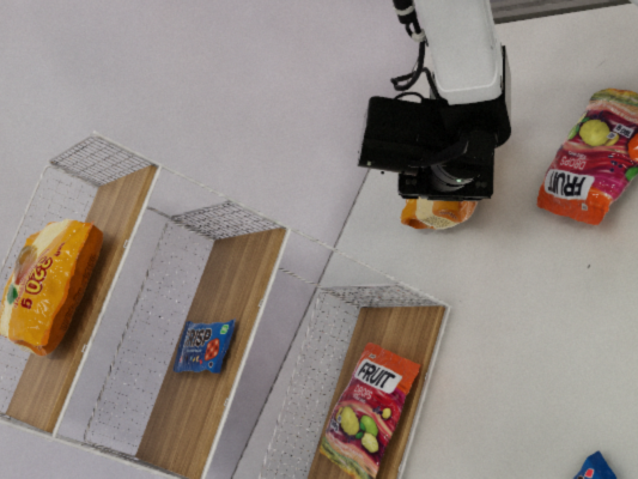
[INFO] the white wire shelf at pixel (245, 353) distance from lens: 0.987 meters
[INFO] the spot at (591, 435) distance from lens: 0.860 meters
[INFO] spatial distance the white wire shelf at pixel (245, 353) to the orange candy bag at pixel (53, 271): 0.220 meters
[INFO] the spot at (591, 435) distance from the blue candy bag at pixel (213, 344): 0.416 meters
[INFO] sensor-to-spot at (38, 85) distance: 1.260 meters
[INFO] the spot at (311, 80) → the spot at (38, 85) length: 0.412 meters
